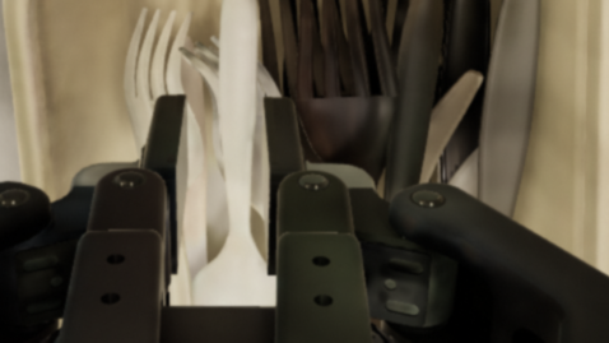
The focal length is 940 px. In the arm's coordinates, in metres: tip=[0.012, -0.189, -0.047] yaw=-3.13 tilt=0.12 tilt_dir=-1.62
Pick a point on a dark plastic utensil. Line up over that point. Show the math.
Dark plastic utensil: at (410, 147)
Going straight down, the gripper lands at: (226, 80)
Gap right in the image ≈ 0.051 m
Gap up in the image ≈ -0.020 m
Image right, in the arm's axes = (cos(yaw), sin(yaw)) = (cos(-3.13), sin(-3.13)) = (-1.000, -0.012)
Image up, in the arm's axes = (-sin(yaw), cos(yaw)) = (0.012, -1.000)
Move = gap right · image right + gap up · image up = 0.051 · (-1.000, -0.012) + (-0.020) · (0.012, -1.000) = (-0.051, 0.019) m
Goal = tip + move = (0.012, -0.189) + (-0.051, 0.019) = (-0.039, -0.170) m
Length of the move = √((-0.051)² + 0.019²) = 0.054 m
Lined up before the move (within 0.02 m)? 0.054 ≥ 0.02, so no
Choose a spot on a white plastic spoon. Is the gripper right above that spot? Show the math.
White plastic spoon: at (250, 281)
Going straight down, the gripper lands at: (226, 80)
Gap right in the image ≈ 0.007 m
Gap up in the image ≈ -0.064 m
Image right, in the arm's axes = (cos(yaw), sin(yaw)) = (cos(-3.13), sin(-3.13)) = (-1.000, -0.012)
Image up, in the arm's axes = (-sin(yaw), cos(yaw)) = (0.012, -1.000)
Move = gap right · image right + gap up · image up = 0.007 · (-1.000, -0.012) + (-0.064) · (0.012, -1.000) = (-0.008, 0.064) m
Goal = tip + move = (0.012, -0.189) + (-0.008, 0.064) = (0.004, -0.125) m
Length of the move = √((-0.008)² + 0.064²) = 0.064 m
Lined up (within 0.02 m)? 0.064 ≥ 0.02, so no
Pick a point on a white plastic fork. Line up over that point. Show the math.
White plastic fork: at (140, 124)
Going straight down, the gripper lands at: (226, 80)
Gap right in the image ≈ -0.025 m
Gap up in the image ≈ -0.019 m
Image right, in the arm's axes = (cos(yaw), sin(yaw)) = (cos(-3.13), sin(-3.13)) = (-1.000, -0.012)
Image up, in the arm's axes = (-sin(yaw), cos(yaw)) = (0.012, -1.000)
Move = gap right · image right + gap up · image up = -0.025 · (-1.000, -0.012) + (-0.019) · (0.012, -1.000) = (0.025, 0.019) m
Goal = tip + move = (0.012, -0.189) + (0.025, 0.019) = (0.037, -0.170) m
Length of the move = √(0.025² + 0.019²) = 0.031 m
Lined up before the move (within 0.02 m)? 0.031 ≥ 0.02, so no
